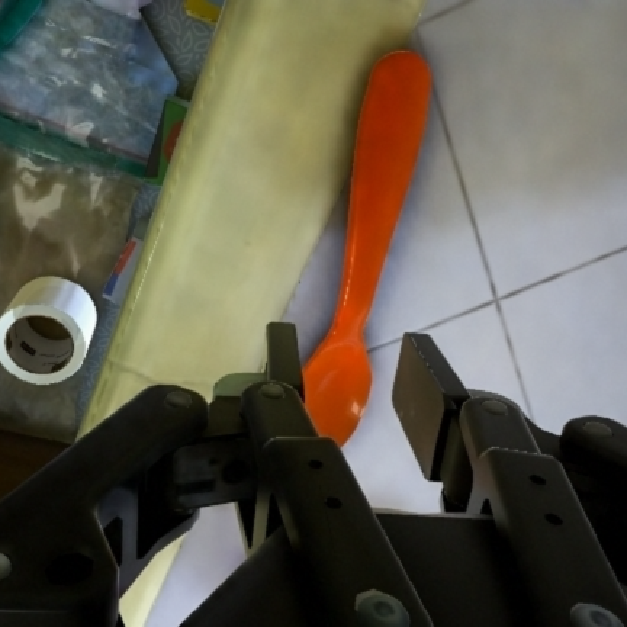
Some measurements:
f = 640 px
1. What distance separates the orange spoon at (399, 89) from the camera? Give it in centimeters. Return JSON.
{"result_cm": 20.8}
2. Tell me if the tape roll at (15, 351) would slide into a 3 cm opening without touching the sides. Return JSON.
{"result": false}
